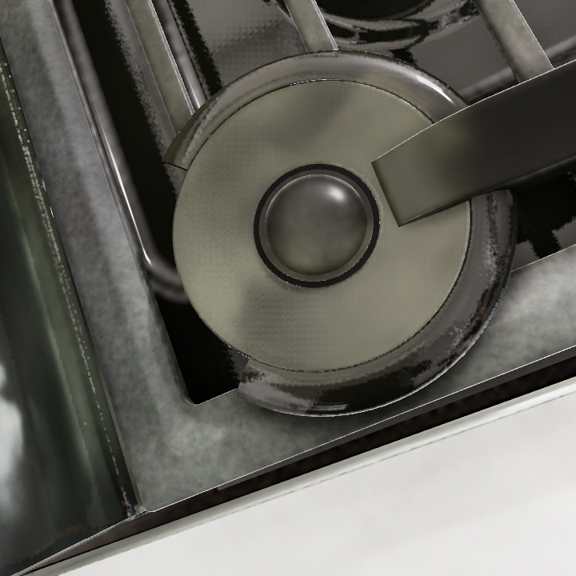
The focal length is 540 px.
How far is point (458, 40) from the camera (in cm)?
22.6
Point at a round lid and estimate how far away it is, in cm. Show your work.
Pixel: (370, 292)
Opposite edges: (421, 68), (430, 382)
Apparent span = √((430 − 421)² + (382 − 68)²) = 314 px
Actual span ≈ 8.7 cm
Depth = focal length × actual span ÷ apparent span = 540 × 8.7 ÷ 314 = 15.0 cm
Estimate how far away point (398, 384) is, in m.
0.140
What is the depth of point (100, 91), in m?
0.243
